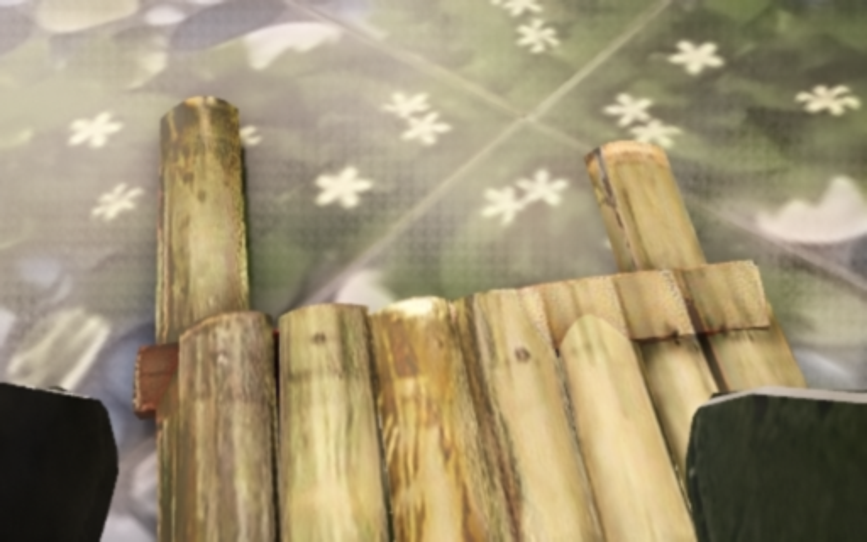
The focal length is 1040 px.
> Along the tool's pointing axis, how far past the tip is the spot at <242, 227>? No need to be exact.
About 10 inches
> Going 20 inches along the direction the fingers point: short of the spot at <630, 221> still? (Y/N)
N
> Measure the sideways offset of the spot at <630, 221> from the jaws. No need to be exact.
Right 3 inches
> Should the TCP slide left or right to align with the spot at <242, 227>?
Left
